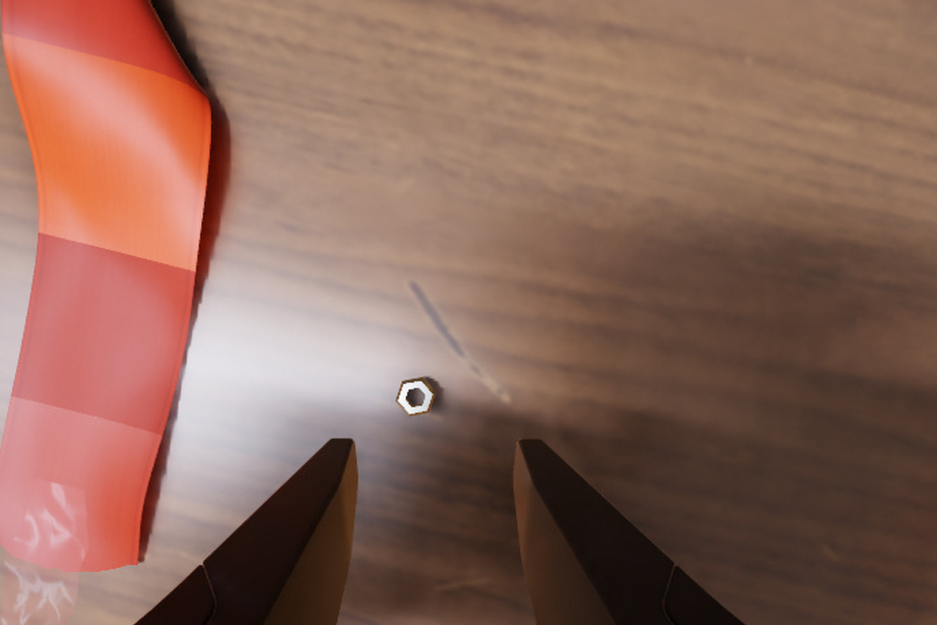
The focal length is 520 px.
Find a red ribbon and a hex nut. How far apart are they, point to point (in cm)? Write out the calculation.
Red ribbon: pixel (134, 322), depth ≈ 12.9 cm
Hex nut: pixel (405, 384), depth ≈ 12.5 cm
Offset across the image ≈ 6.9 cm
Depth offset = 12.9 - 12.5 = 0.4 cm
Straight-line distance = √(offset across the image² + depth offset²) = √(6.9² + 0.4²) = 6.9 cm
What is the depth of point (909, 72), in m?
0.12
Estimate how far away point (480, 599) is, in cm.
13.4
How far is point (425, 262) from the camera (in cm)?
12.8
